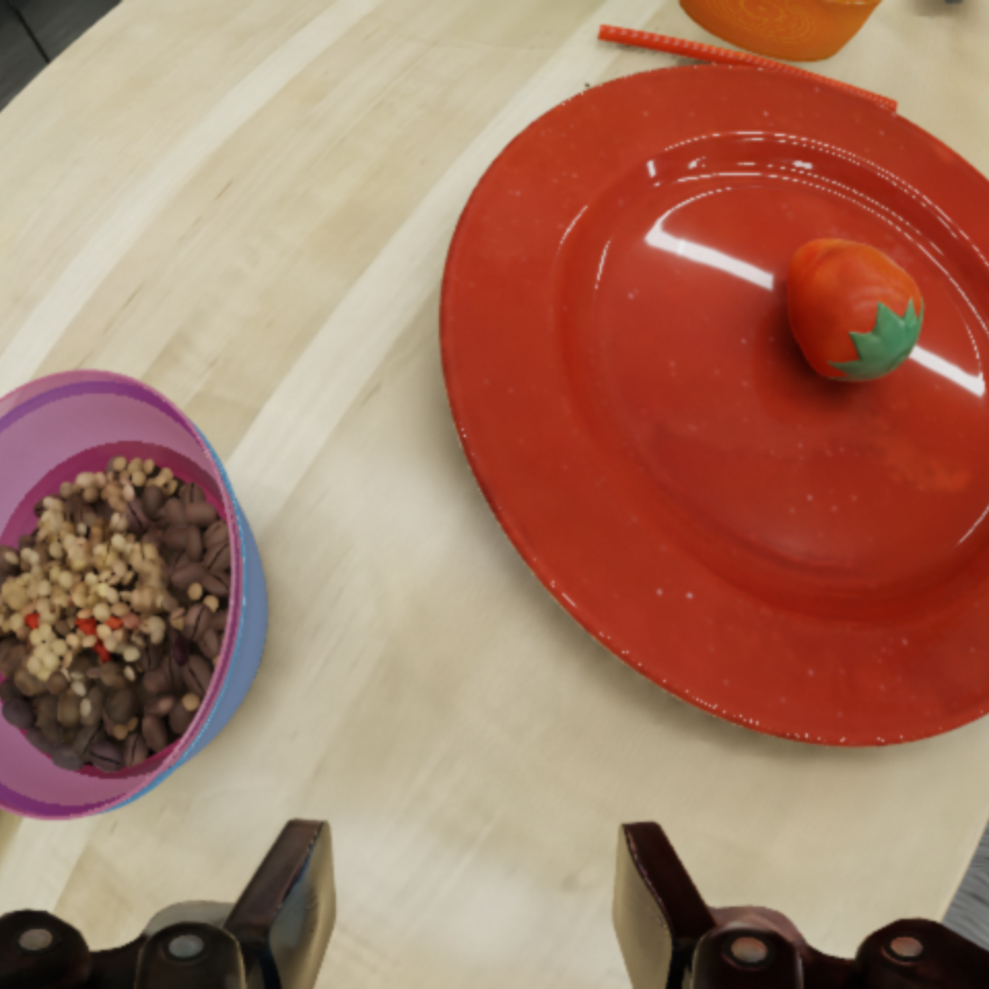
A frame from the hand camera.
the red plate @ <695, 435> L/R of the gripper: right
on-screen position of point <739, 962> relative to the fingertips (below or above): below
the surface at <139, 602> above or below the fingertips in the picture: above
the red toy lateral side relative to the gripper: right
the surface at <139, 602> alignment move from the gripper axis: 9.1cm to the left; 3.7cm up
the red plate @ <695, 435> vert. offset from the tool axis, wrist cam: 8.4cm up
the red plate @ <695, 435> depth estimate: 20.1cm
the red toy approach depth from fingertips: 5.9cm
